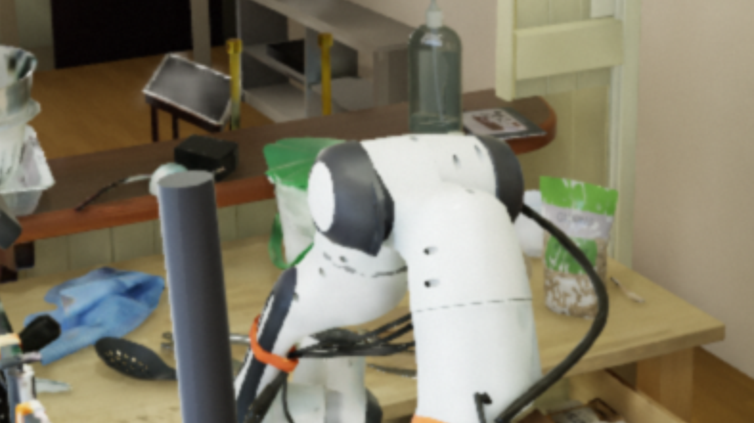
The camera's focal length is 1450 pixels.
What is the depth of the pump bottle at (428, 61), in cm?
262.6
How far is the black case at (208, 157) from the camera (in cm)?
254.3
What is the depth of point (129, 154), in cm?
263.4
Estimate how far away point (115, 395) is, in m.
2.10
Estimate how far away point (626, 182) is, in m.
2.99
